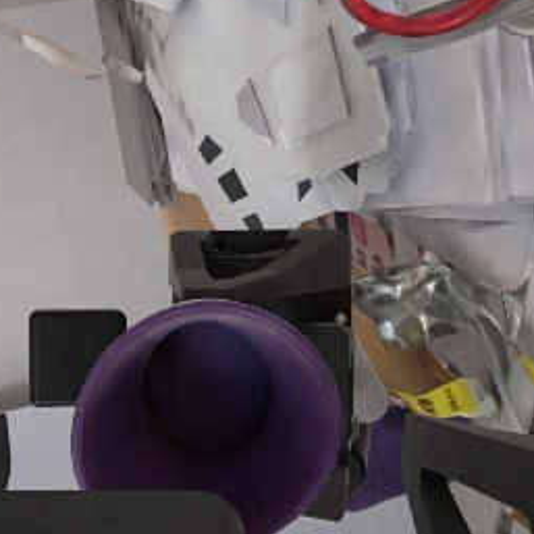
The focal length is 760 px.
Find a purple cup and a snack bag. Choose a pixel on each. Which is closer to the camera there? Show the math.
Purple cup: pixel (196, 381), depth ~ 24.4 cm
Snack bag: pixel (395, 306), depth ~ 54.5 cm
Depths: 24.4 < 54.5
Answer: purple cup
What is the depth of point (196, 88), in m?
0.966
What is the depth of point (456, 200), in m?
0.466
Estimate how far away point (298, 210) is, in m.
0.734
